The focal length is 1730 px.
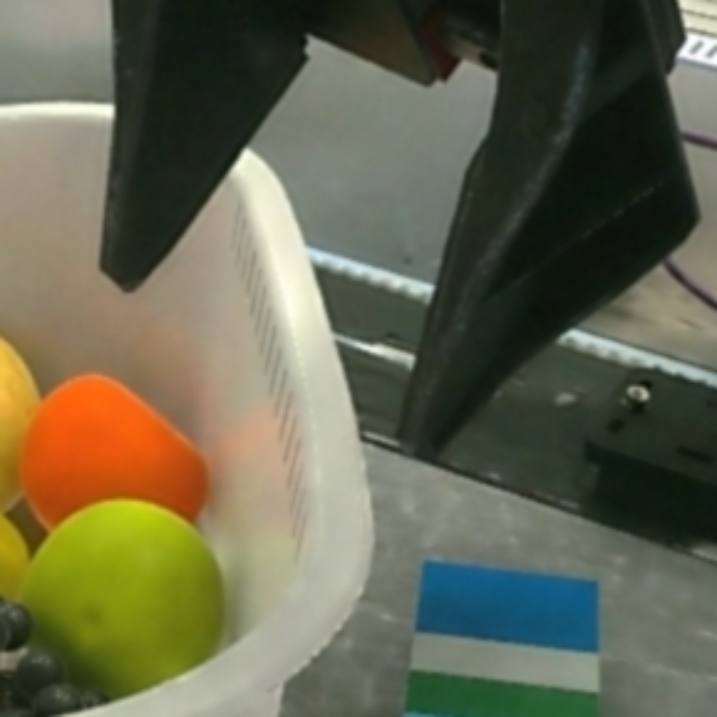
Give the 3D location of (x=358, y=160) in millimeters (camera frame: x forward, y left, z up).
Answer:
(966, 0, 110)

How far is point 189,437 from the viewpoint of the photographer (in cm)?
68.0

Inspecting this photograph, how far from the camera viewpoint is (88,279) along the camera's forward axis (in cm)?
68.1

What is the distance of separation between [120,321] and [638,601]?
23.0cm

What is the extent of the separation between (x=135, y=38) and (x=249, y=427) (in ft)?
0.681

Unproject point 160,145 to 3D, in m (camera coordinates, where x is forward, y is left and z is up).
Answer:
(0.391, 0.045, 0.048)

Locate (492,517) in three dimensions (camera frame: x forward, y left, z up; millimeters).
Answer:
(701, -54, -64)

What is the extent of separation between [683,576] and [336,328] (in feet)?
0.728

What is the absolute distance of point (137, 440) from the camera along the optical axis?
61.1 cm

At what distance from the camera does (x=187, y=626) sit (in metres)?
0.554

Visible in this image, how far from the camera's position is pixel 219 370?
24.72 inches

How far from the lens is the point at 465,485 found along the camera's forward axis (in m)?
0.719

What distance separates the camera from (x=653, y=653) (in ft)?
2.092

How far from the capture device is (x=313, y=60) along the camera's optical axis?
42.45 inches

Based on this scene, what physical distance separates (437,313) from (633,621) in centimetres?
33.9

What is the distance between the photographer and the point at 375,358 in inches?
31.47
